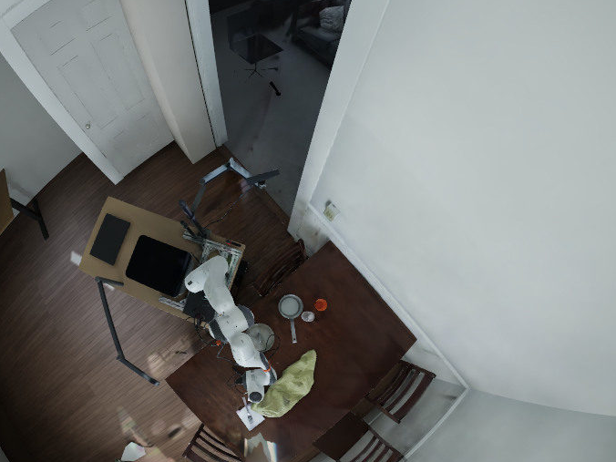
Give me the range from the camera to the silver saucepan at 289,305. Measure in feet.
5.9 feet
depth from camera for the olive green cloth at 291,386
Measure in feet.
5.3 feet
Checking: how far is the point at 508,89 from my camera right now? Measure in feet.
1.6 feet
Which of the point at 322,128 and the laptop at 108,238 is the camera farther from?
the laptop at 108,238
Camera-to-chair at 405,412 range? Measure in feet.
5.0 feet
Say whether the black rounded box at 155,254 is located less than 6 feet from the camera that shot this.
yes
